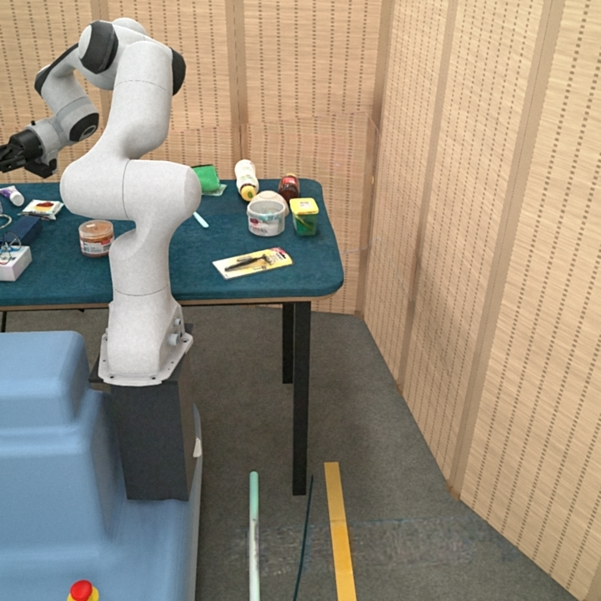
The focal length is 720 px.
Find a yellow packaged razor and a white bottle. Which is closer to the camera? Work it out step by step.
Yellow packaged razor: pixel (279, 259), depth ≈ 181.7 cm
White bottle: pixel (245, 170), depth ≈ 220.2 cm
Compare the depths: 181.7 < 220.2
Answer: yellow packaged razor
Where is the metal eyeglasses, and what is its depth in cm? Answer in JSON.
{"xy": [14, 243], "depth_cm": 175.6}
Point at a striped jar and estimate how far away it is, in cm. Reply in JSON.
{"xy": [90, 248], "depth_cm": 181.2}
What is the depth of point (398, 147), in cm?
241.5
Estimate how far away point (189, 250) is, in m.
1.861
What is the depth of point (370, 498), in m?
2.133
